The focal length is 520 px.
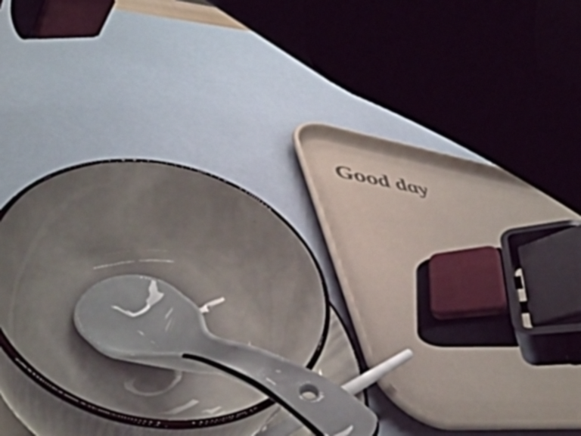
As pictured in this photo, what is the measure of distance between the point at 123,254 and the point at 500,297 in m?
0.158

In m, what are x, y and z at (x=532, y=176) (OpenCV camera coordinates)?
(0.008, -0.001, 0.017)

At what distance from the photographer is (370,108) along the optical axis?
53.3 centimetres

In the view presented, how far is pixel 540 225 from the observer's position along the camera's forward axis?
0.153 meters

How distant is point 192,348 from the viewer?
193 millimetres

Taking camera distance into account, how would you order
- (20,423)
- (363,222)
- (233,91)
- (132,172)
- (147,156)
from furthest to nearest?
(233,91) > (363,222) > (147,156) > (132,172) > (20,423)

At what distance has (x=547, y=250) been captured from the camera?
0.148 metres

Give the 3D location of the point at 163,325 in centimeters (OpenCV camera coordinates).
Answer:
(-5.2, 4.4, 21.0)

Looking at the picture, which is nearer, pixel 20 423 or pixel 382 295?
pixel 20 423

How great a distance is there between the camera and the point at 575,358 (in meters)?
0.137

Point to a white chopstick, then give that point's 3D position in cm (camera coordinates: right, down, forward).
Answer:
[365, 381], at (3.1, 6.8, 21.6)

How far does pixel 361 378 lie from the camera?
21.6 cm

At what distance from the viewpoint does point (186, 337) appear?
0.201 metres

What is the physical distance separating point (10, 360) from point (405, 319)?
22.7 cm

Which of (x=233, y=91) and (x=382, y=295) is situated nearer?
(x=382, y=295)

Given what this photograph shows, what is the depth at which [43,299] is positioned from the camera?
19.9 cm

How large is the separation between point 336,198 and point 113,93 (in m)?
0.179

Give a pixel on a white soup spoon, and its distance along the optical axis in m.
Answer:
(131, 325), 0.210 m

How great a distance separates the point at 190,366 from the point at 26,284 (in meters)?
0.071
